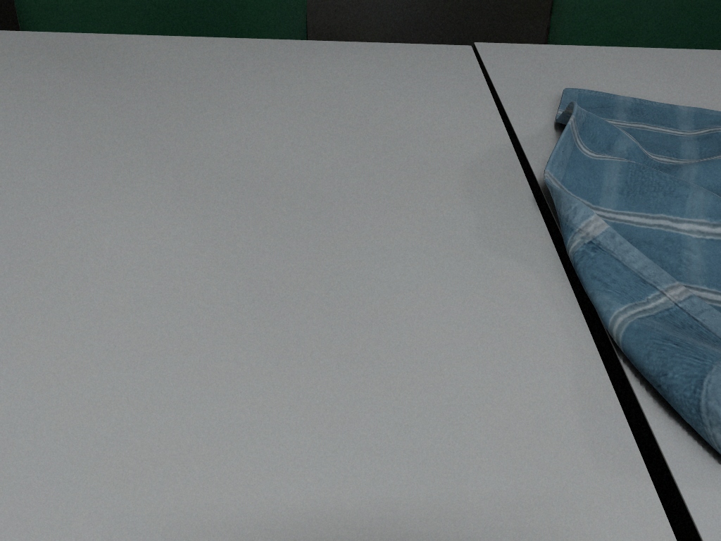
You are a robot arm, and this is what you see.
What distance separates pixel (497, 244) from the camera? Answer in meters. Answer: 0.364 meters, roughly.
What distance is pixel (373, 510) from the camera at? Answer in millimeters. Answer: I'd say 225 millimeters.
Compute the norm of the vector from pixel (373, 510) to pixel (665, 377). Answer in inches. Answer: I'd say 5.2 inches.
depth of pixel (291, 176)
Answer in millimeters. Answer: It's 422 millimeters away.
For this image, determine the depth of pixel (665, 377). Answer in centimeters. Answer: Close to 25.9 centimeters.
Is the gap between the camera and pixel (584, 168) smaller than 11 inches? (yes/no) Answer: No
